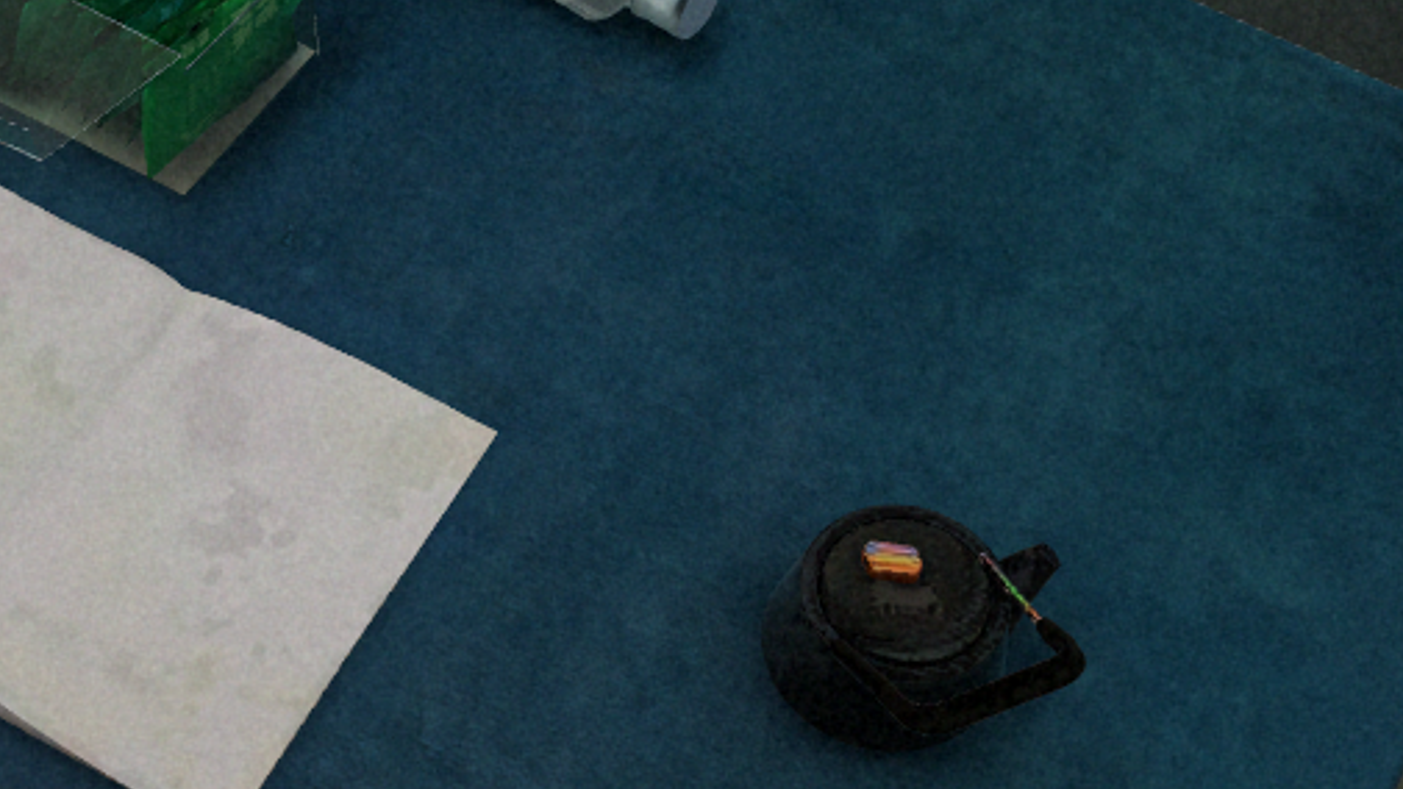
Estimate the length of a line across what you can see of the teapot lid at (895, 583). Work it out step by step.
Physical size ~ 6.3 cm
Opposite edges: (847, 535), (962, 649)
Apparent size = sqrt((962 - 847)**2 + (649 - 535)**2) = 162 px
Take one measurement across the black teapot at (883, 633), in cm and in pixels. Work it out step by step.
Physical size ~ 11.9 cm
Opposite edges: (775, 684), (1055, 554)
Apparent size = sqrt((1055 - 775)**2 + (684 - 554)**2) = 309 px
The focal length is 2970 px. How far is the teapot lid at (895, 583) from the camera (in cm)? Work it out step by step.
Distance from the camera = focal length * physical size / apparent size = 2970 * 6.3 / 162 = 115.5 cm
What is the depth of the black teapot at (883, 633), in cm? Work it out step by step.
Distance from the camera = focal length * physical size / apparent size = 2970 * 11.9 / 309 = 114.4 cm
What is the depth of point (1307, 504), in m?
1.225
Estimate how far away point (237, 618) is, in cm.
116.6
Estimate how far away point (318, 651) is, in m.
1.159
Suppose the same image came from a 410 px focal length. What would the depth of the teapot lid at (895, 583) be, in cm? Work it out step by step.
Distance from the camera = focal length * physical size / apparent size = 410 * 6.3 / 162 = 15.9 cm
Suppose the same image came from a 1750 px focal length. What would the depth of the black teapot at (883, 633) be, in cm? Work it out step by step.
Distance from the camera = focal length * physical size / apparent size = 1750 * 11.9 / 309 = 67.4 cm
